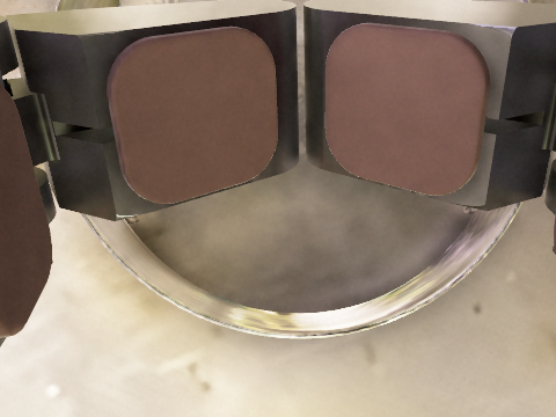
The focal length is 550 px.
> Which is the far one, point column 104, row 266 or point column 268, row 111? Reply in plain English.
I think point column 104, row 266.
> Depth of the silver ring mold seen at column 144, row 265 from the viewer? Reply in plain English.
It's 14.5 cm away.
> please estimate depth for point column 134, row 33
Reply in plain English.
Around 9.1 cm.
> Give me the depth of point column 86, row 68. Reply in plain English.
Roughly 8.9 cm from the viewpoint.
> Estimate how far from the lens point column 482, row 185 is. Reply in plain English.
Roughly 9.8 cm.
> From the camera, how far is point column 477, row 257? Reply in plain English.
Its depth is about 13.5 cm.
